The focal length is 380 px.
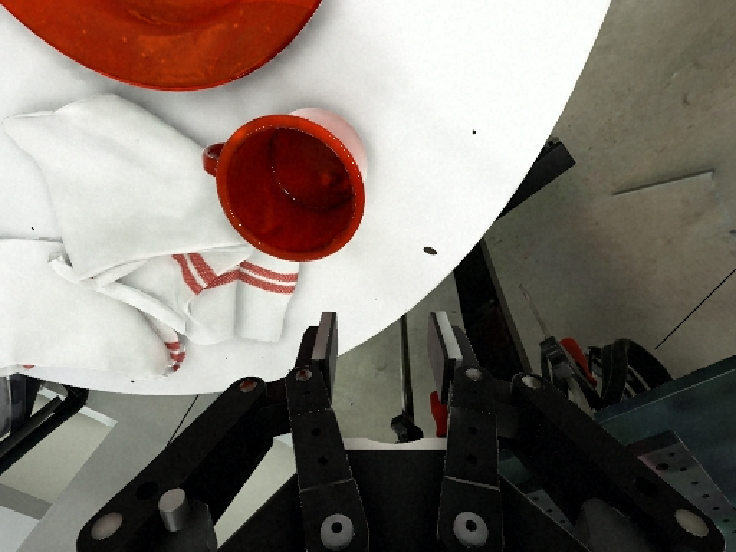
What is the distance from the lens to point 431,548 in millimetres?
76

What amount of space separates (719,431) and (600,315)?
985 mm

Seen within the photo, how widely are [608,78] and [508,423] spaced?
1037 mm

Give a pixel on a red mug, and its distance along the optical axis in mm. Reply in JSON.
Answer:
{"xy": [281, 194], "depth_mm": 304}

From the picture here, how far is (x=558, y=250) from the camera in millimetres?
1104

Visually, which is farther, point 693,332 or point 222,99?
point 693,332

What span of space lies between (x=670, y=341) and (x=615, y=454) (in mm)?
1472

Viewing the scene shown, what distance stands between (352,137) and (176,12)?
0.443ft

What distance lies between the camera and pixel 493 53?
9.80 inches

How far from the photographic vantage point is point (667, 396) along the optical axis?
1.012 feet

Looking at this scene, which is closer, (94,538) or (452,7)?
(94,538)

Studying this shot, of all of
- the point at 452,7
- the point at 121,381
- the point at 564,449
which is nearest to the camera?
the point at 564,449

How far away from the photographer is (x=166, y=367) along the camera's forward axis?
0.393 meters

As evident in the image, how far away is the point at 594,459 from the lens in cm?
9.3

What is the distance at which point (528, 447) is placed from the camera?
0.395 ft

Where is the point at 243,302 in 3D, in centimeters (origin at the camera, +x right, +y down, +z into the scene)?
(-12.2, 2.6, 37.0)

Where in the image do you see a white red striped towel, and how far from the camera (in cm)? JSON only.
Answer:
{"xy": [105, 186], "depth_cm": 31.1}

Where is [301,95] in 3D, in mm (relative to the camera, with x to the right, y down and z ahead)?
(-49, -131, 274)

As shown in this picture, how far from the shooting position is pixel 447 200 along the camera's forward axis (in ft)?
0.996
